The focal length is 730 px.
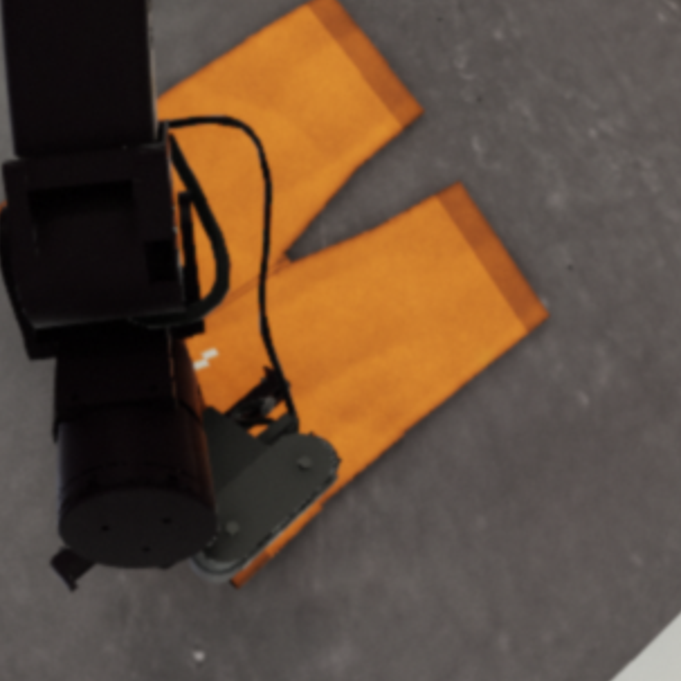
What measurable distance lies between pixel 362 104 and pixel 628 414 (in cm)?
32.5

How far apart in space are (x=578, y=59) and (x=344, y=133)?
225 millimetres

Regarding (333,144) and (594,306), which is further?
(594,306)

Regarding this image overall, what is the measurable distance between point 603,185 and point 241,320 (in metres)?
0.315

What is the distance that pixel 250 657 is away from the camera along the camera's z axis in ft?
1.628

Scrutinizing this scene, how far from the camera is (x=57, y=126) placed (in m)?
0.226

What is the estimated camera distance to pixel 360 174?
531 mm

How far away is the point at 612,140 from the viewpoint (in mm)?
572

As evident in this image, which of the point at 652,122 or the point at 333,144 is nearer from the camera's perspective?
the point at 333,144

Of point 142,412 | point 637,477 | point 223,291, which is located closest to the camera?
point 142,412

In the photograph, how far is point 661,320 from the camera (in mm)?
570

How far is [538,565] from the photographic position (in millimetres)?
538

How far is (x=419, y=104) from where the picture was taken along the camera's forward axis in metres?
0.537

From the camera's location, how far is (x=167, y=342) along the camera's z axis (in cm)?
28.1

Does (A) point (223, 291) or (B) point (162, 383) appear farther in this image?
(A) point (223, 291)

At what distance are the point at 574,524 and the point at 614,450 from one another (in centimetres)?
6.9

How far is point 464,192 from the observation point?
1.769ft

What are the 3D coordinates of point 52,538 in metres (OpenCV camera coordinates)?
(-0.202, 0.142, 0.477)

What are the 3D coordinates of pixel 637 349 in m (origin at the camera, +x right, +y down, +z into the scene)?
(0.242, 0.012, 0.564)

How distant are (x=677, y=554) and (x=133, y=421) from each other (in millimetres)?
492

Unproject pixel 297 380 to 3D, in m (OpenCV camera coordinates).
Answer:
(-0.030, 0.028, 0.509)

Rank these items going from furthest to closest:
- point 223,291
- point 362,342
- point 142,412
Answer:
point 362,342 → point 223,291 → point 142,412

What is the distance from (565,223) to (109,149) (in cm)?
41.7
